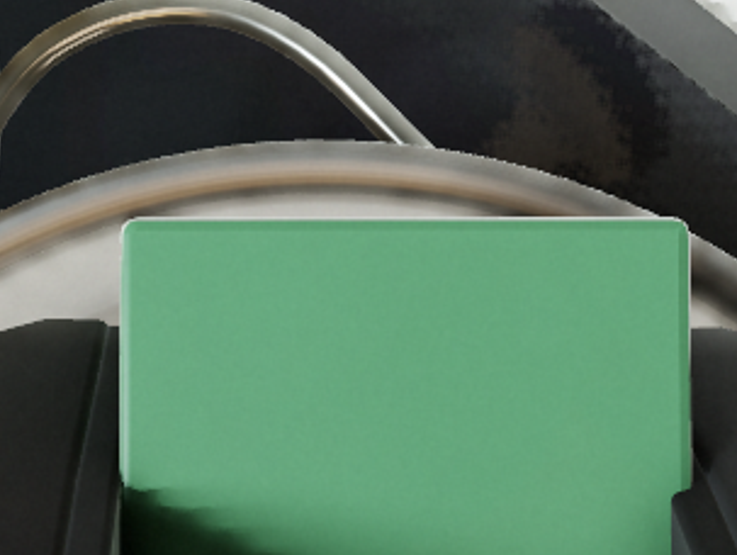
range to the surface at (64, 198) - 13.3 centimeters
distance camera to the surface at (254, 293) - 7.5 centimeters
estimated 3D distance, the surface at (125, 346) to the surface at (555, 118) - 12.0 centimeters
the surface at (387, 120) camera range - 14.8 centimeters
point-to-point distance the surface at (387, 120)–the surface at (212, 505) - 7.8 centimeters
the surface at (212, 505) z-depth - 7.4 centimeters
